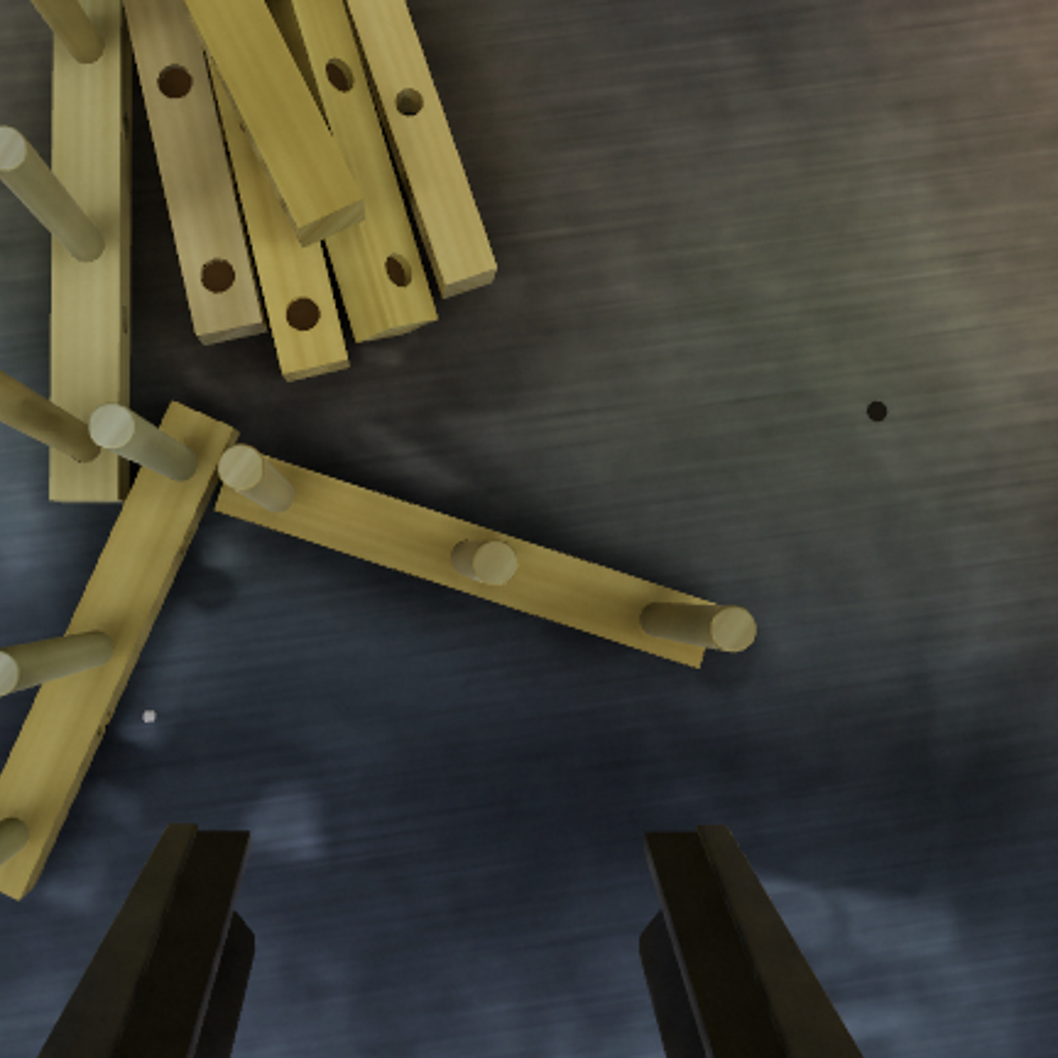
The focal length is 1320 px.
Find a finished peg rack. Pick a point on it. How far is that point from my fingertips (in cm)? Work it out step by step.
Where the fingertips would meet: pixel (446, 872), depth ≈ 19.4 cm
Finished peg rack: pixel (324, 505), depth ≈ 35.0 cm
Forward = object depth - fingertip depth = 35.0 - 19.4 = 15.6 cm
Right of the fingertips ≈ -3.1 cm
Down from the fingertips ≈ -5.7 cm
Total distance = √(forward² + right² + down²) = √(15.6² + (-3.1)² + (-5.7)²) = 16.9 cm
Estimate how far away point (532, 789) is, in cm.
36.3
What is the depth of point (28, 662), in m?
0.27
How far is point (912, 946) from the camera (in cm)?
36.5
